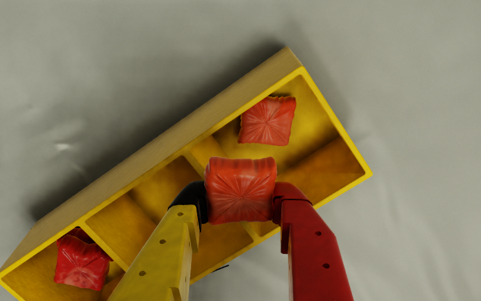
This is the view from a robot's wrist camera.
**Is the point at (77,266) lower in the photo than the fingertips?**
Yes

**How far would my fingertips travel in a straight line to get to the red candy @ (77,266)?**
About 90 mm

